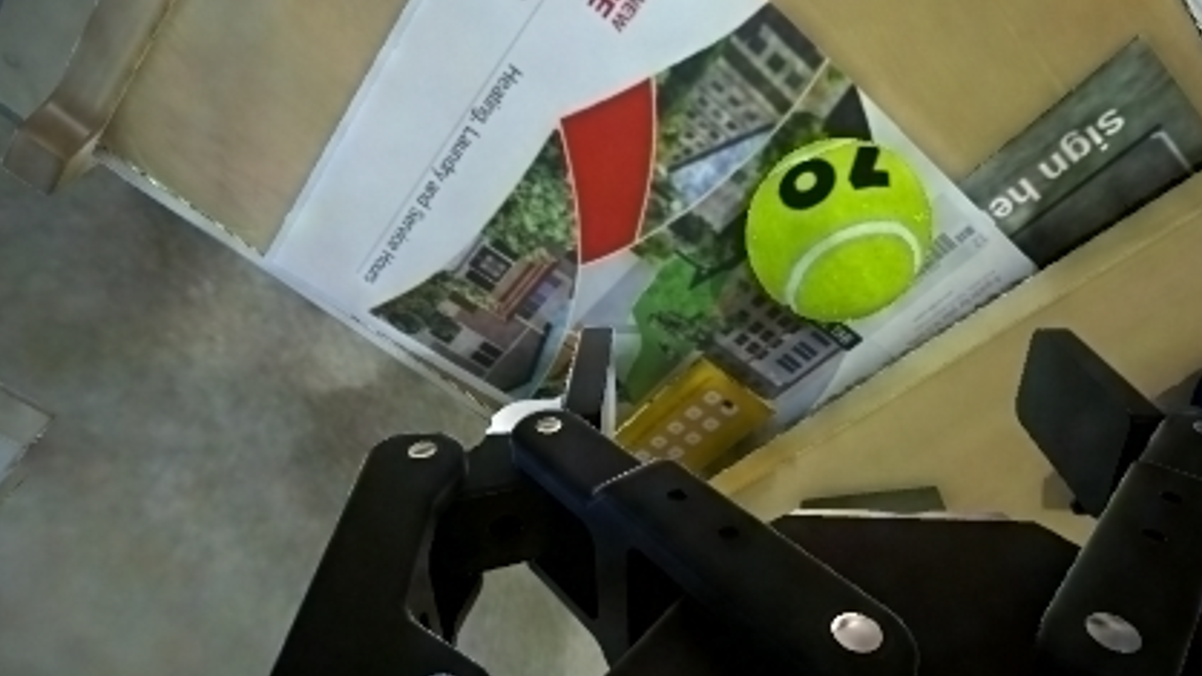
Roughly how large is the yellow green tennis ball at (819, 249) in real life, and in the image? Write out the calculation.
Real size ≈ 6.3 cm
Endpoints: (773, 296), (905, 164)
Apparent size = sqrt((905 - 773)^2 + (296 - 164)^2) = 187 px
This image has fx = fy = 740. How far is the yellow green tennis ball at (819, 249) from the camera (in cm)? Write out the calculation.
Depth = focal length * real size / apparent size = 740 * 6.3 / 187 = 24.9 cm
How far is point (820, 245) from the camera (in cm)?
24.7
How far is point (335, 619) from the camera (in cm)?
8.0
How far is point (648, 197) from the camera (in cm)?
30.6
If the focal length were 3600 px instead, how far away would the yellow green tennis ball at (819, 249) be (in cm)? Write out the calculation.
Depth = focal length * real size / apparent size = 3600 * 6.3 / 187 = 121.3 cm
